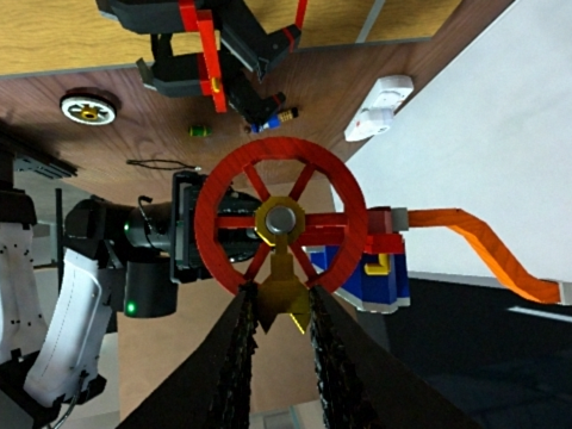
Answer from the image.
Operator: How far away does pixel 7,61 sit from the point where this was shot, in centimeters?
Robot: 28 centimeters.
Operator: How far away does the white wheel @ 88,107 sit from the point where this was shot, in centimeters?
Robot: 37 centimeters.
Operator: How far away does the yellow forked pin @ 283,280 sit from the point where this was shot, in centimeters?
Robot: 9 centimeters.
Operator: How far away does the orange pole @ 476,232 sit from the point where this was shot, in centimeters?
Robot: 19 centimeters.
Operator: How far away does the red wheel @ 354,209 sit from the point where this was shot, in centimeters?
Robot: 11 centimeters.
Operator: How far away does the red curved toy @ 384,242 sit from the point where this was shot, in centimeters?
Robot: 13 centimeters.
